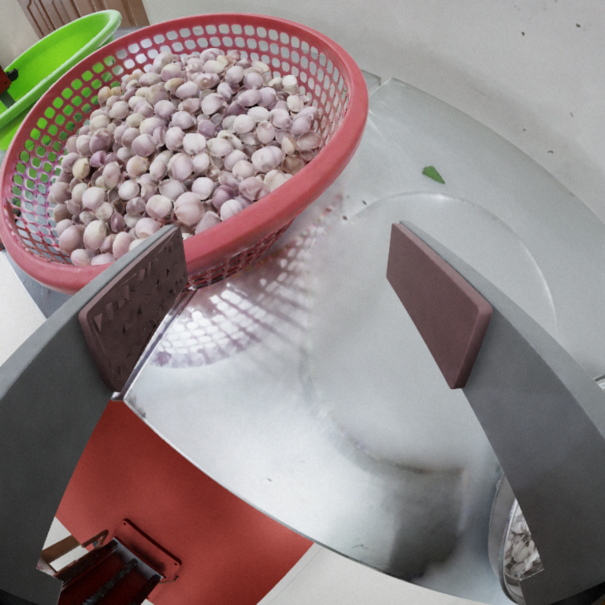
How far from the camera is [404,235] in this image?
0.082 m

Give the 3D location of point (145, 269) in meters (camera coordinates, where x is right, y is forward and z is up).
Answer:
(-0.038, 0.068, 0.008)

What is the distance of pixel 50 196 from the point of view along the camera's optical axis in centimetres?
24.5

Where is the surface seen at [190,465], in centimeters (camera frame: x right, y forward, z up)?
(-23.5, 55.2, -34.3)

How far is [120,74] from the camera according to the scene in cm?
27.8

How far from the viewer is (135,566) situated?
16.81 inches

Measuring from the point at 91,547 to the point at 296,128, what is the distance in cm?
98.2

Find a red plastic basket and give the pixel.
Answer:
(339, 157)

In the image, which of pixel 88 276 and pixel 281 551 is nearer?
pixel 88 276

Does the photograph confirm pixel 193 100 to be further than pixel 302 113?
No

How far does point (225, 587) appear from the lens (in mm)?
468

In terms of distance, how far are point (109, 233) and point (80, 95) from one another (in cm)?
22.1

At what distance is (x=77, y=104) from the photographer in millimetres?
349

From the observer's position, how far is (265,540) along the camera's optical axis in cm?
50.8

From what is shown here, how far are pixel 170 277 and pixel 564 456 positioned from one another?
9.6cm

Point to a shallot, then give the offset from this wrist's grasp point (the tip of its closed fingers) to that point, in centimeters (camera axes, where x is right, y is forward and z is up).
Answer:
[198, 142], offset (-9.3, 15.4, 13.4)

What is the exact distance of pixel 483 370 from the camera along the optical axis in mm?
48

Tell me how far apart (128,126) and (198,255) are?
0.222m

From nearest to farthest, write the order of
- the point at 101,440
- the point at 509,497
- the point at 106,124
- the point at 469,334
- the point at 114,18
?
the point at 469,334 → the point at 509,497 → the point at 106,124 → the point at 114,18 → the point at 101,440
